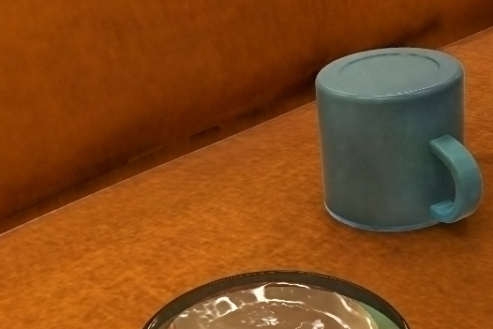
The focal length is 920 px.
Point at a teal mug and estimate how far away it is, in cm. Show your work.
Pixel: (423, 165)
Edge pixels: (389, 47), (407, 230)
Size in pixels = sqrt((407 - 389)^2 + (230 - 47)^2) = 184 px
Real size ≈ 11.0 cm
Distance from the camera = focal length * real size / size in pixels = 920 * 11.0 / 184 = 55.0 cm
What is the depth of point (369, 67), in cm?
53.2
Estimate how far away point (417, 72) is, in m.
0.512
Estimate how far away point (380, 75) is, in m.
0.518
